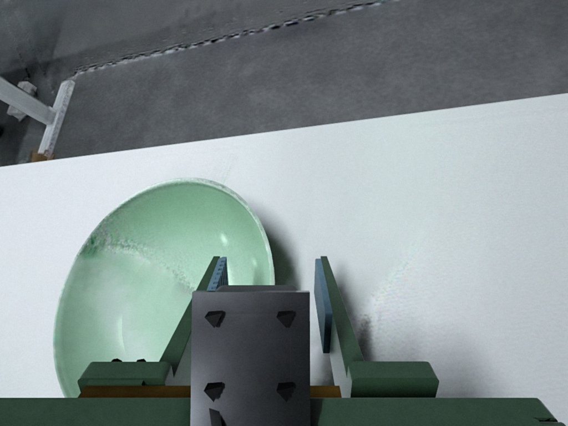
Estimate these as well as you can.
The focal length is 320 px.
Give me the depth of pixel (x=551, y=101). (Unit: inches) 8.7 inches.
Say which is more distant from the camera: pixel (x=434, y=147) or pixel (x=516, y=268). Pixel (x=434, y=147).
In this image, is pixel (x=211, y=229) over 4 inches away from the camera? Yes.
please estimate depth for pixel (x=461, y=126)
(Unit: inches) 9.3 inches.
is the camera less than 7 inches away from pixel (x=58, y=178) No.
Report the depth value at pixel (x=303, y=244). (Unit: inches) 9.6 inches.
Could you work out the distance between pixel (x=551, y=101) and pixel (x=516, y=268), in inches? 4.8 inches.
